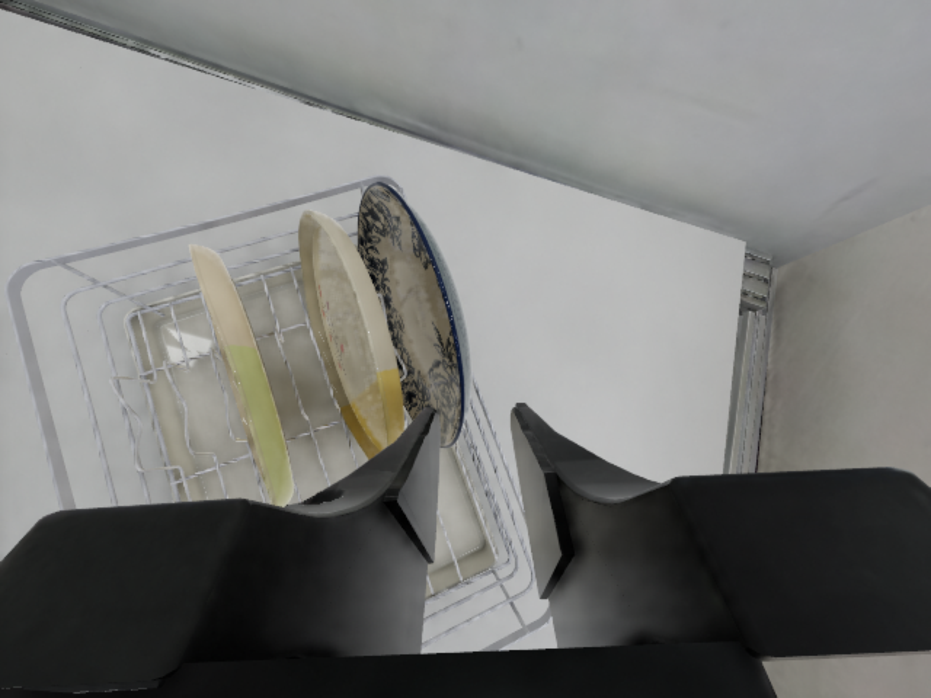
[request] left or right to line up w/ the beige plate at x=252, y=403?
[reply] left
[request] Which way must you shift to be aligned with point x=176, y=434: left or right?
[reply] left
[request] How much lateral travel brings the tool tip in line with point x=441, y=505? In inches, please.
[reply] left by 1 in
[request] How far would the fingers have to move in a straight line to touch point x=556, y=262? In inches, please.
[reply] around 16 in
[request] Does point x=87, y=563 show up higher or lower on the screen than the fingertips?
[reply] lower
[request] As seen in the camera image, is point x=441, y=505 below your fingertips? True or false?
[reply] true
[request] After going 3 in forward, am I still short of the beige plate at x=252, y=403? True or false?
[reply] false
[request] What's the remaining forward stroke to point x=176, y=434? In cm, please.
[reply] around 12 cm
